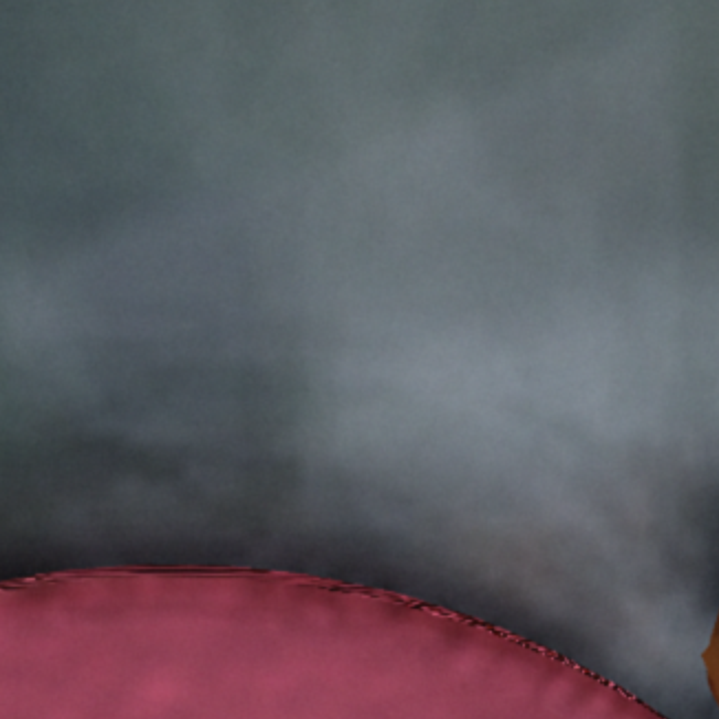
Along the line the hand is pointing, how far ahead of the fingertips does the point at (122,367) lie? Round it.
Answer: 0.01 m
